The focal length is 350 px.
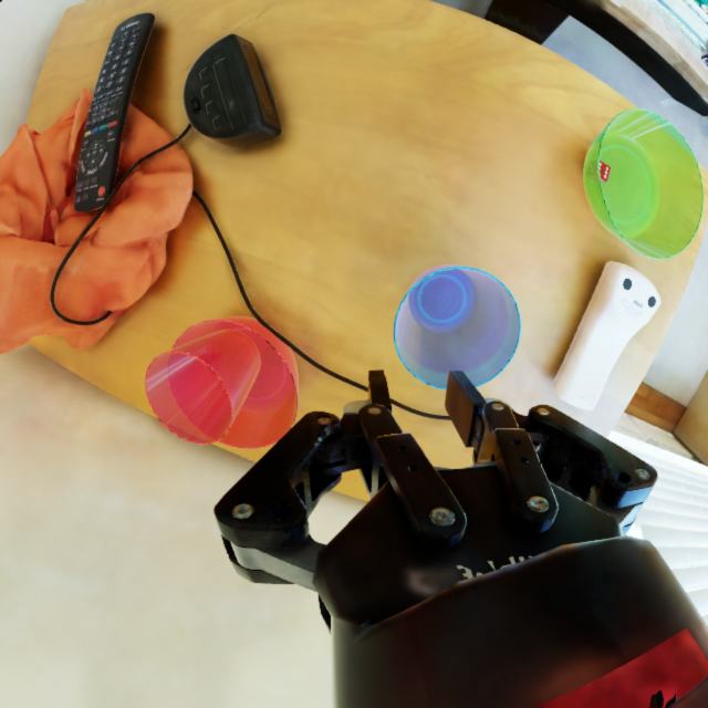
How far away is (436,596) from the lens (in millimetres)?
41

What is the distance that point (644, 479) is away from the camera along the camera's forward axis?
77 mm

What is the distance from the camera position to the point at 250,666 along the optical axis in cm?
17.9

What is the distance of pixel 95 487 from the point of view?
0.263 meters

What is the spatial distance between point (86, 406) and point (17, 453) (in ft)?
0.395

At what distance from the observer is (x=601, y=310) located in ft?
0.756

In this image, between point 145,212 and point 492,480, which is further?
point 145,212

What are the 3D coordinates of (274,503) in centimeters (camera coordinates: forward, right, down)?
(7.9, -2.0, 3.7)

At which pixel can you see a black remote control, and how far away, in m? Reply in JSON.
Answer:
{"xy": [106, 146], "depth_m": 0.204}

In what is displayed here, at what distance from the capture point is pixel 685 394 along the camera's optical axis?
1.016m

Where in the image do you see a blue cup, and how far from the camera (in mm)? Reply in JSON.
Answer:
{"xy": [458, 320], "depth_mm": 274}

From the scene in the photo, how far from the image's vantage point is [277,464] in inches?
3.74

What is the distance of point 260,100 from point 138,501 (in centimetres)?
36.9

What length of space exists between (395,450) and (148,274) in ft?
0.902

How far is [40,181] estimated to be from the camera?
7.90 inches

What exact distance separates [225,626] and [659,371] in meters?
1.552

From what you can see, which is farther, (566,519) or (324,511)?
(324,511)

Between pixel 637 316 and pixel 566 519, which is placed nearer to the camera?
pixel 566 519

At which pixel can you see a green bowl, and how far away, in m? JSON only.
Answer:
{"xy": [651, 199], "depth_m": 0.208}

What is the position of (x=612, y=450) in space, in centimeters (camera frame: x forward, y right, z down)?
(9.2, 8.8, 3.3)
